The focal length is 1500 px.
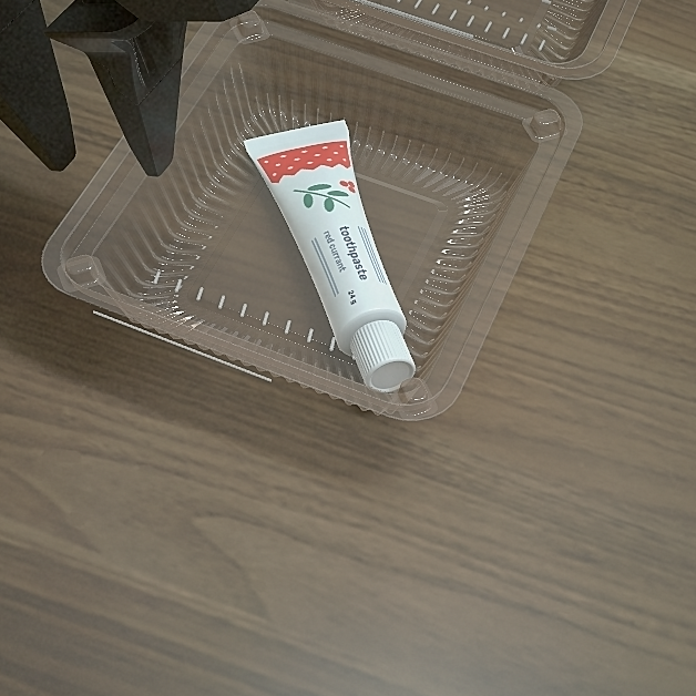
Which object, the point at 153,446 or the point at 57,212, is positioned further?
the point at 57,212

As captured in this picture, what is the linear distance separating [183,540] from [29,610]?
50mm

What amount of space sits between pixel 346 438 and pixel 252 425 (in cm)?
3.1

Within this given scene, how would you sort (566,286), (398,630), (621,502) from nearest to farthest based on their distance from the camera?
(398,630), (621,502), (566,286)

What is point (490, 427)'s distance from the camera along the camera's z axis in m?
0.490

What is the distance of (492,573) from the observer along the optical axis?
0.459m

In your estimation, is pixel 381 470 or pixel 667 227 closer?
pixel 381 470

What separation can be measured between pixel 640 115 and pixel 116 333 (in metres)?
0.219

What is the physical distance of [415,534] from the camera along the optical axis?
46.6 centimetres

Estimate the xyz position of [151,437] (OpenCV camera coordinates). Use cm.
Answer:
(-6.3, 2.9, 48.2)

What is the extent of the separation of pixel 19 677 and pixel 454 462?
15.0cm

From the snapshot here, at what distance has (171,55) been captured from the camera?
46.2 cm

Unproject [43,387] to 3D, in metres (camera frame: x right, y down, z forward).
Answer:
(-0.099, 0.013, 0.491)

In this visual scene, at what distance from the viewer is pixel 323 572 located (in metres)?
0.457

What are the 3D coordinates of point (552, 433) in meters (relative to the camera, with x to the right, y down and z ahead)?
(0.067, 0.028, 0.490)

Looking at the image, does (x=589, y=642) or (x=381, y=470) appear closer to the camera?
(x=589, y=642)

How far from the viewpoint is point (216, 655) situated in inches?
17.31

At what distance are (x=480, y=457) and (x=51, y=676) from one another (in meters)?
0.150

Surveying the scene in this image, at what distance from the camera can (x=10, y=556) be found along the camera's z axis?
455 millimetres

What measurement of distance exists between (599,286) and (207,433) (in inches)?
5.83

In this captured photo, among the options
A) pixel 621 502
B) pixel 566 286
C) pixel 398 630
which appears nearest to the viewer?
pixel 398 630

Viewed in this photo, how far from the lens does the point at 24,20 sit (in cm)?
48.3

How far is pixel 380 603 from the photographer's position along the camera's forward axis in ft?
1.482
